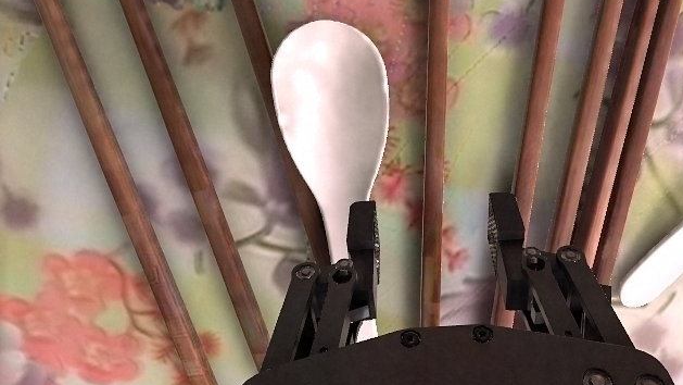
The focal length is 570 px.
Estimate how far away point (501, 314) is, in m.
0.227
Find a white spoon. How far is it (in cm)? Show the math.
Position in the image: (341, 98)
Edges: (287, 149), (387, 129)
Size in the image = sqrt((387 - 287)^2 + (149 - 129)^2) = 102 px
Physical size ≈ 3.5 cm
Distance from the camera = focal length * physical size / size in the image = 570 * 3.5 / 102 = 19.6 cm
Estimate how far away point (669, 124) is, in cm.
21.2
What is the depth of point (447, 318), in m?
0.236
